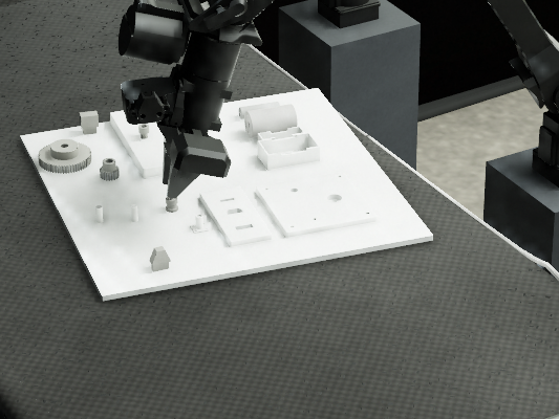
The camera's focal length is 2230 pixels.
The large grey gear at pixel column 54, row 157 lies at roughly 2.64 m from the camera.
The camera is separated from the grey rectangular peg at pixel column 88, row 126 by 2.70 m.
Seen from the camera, the surface at column 133, row 174 lies at a depth of 2.62 m.
